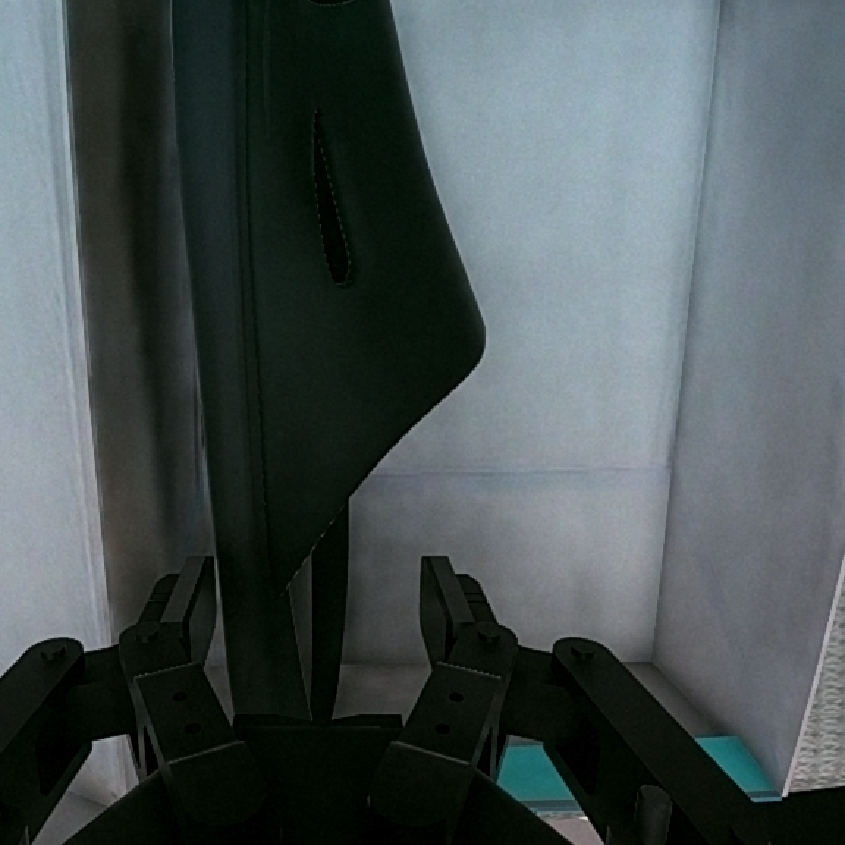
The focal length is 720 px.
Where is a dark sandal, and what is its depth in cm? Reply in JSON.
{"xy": [269, 187], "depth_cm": 17.6}
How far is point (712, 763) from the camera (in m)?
0.118
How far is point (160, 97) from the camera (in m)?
0.244
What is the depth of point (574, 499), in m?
0.312
